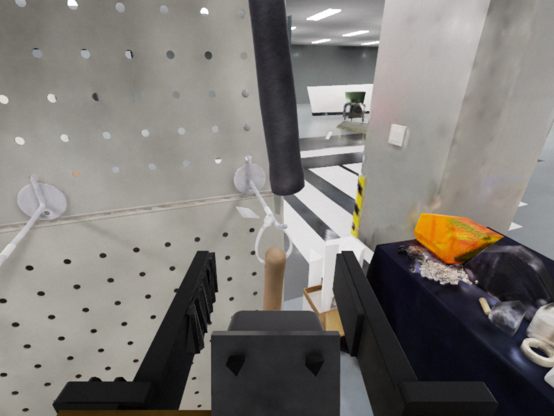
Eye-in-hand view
Quick one: depth of the off-white block at <543, 324>, in m?
=> 0.868 metres
Verify: the surface at <61, 329> has smaller depth from the camera than the translucent grey chunk at <503, 314>.
=> yes
How far do you reckon the translucent grey chunk at <503, 314> is from the off-white block at <543, 324>, in m?
=> 0.095 metres
